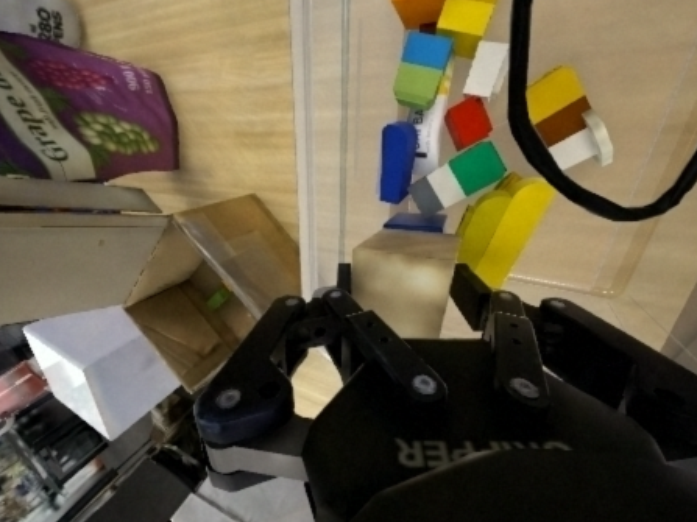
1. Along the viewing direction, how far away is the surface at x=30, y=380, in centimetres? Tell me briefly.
About 48.9 centimeters from the camera.
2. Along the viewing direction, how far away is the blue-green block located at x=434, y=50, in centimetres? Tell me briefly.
About 18.5 centimeters from the camera.
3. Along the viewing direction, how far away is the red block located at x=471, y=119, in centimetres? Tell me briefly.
About 19.7 centimeters from the camera.
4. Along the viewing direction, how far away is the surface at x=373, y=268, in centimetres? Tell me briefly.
About 14.3 centimeters from the camera.
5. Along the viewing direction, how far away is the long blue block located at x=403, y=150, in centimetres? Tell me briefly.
About 21.3 centimeters from the camera.
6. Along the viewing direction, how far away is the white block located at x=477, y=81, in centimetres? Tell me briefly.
About 18.7 centimeters from the camera.
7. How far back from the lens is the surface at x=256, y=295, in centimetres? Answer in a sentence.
That's 27.1 centimeters.
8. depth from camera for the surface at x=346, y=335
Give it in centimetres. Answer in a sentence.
The surface at x=346, y=335 sits about 9.5 centimeters away.
